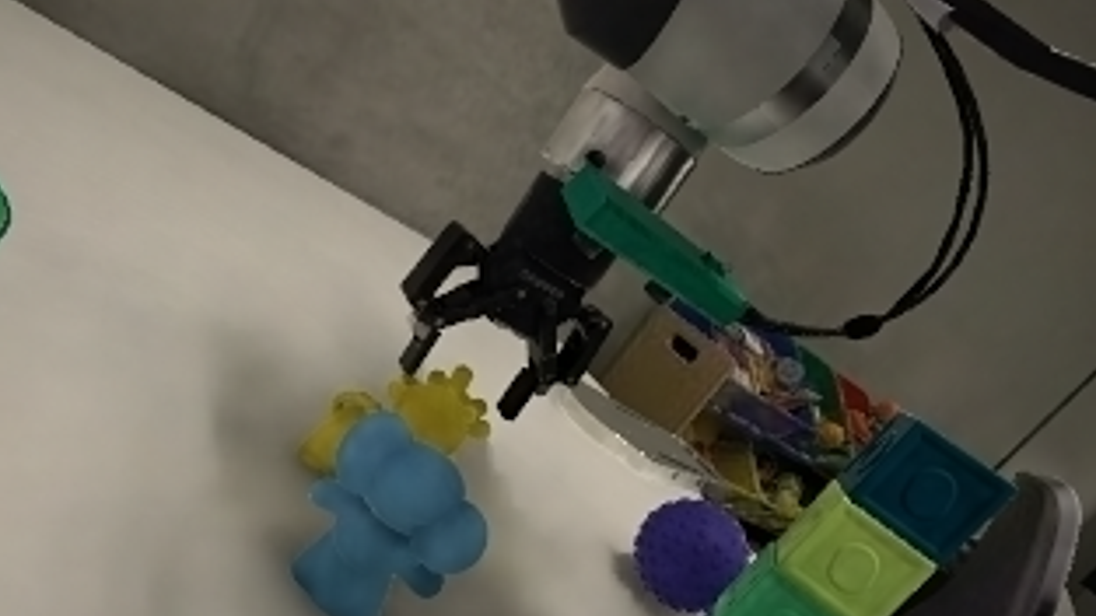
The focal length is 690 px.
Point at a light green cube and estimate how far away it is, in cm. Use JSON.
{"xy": [852, 540], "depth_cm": 36.0}
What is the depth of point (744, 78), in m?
0.31
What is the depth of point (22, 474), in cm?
26.7
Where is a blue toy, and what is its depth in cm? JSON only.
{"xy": [411, 537], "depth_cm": 29.0}
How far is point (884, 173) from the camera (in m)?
1.80
